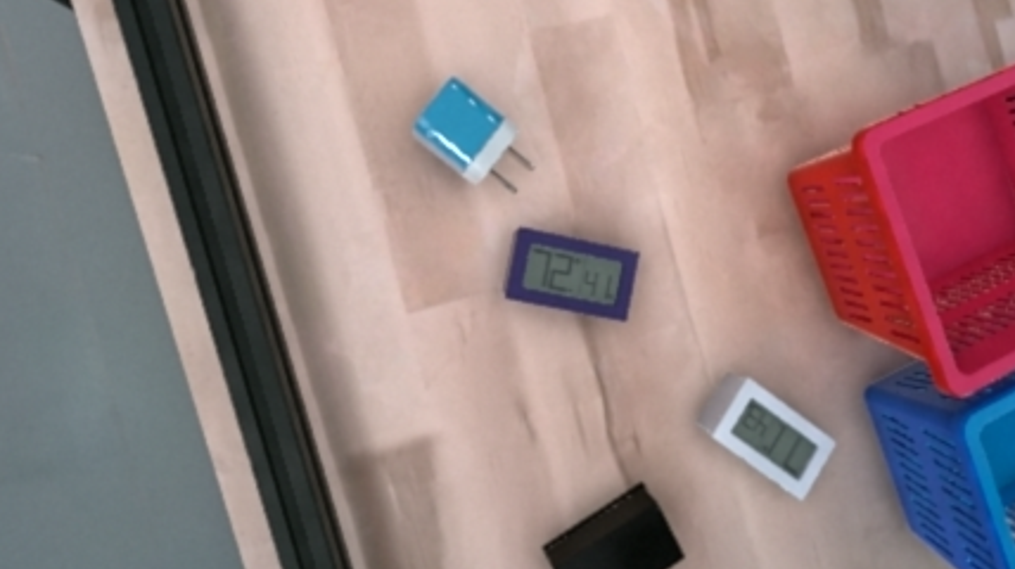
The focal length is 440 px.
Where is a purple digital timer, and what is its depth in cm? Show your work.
Position in the image: (560, 285)
Endpoints: (507, 261), (632, 286)
Span in the image = sqrt((632 - 507)**2 + (286 - 261)**2) = 127 px
True span ~ 5.8 cm
Distance = focal length * true span / span in the image = 440 * 5.8 / 127 = 20.1 cm
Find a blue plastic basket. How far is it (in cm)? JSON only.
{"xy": [1011, 458], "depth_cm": 24.2}
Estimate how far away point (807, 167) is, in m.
0.21
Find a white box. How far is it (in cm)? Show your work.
Position in the image: (755, 416)
Endpoints: (713, 395), (820, 471)
Span in the image = sqrt((820 - 713)**2 + (471 - 395)**2) = 131 px
True span ~ 5.9 cm
Distance = focal length * true span / span in the image = 440 * 5.9 / 131 = 19.8 cm
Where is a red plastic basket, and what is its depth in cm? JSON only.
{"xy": [956, 178], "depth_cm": 24.0}
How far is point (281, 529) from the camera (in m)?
0.17
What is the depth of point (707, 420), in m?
0.21
